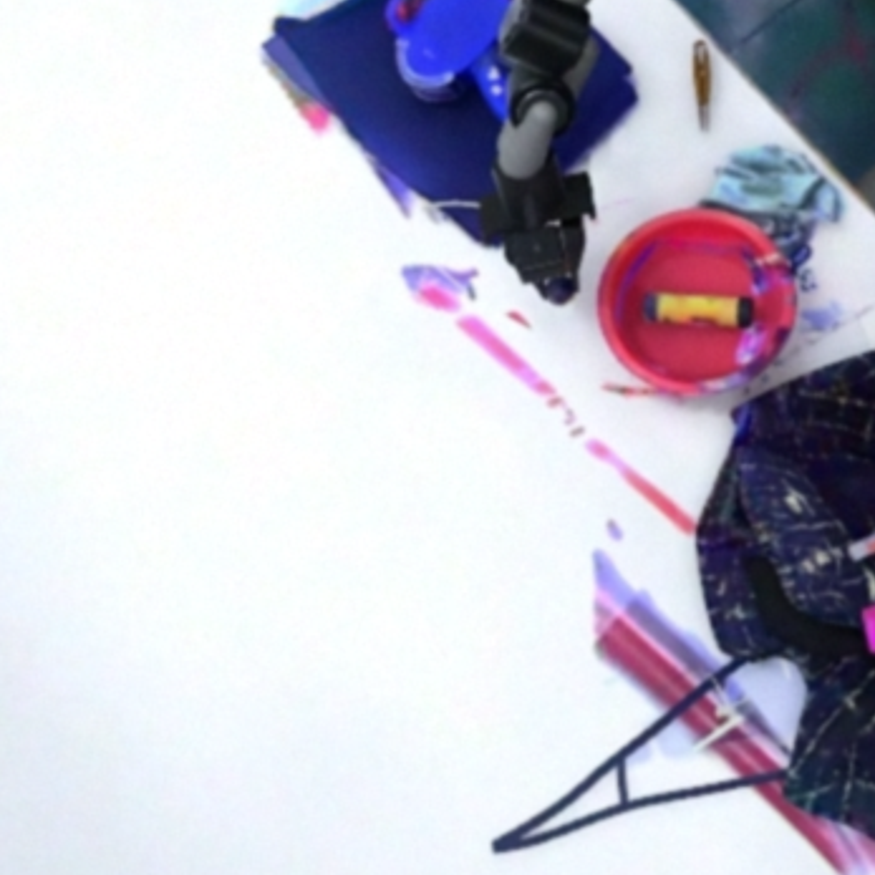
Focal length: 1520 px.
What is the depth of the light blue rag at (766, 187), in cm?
147.0
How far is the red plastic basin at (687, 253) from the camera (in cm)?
140.5
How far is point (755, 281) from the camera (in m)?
1.461
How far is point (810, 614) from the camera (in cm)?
133.0
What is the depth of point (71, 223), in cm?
162.3
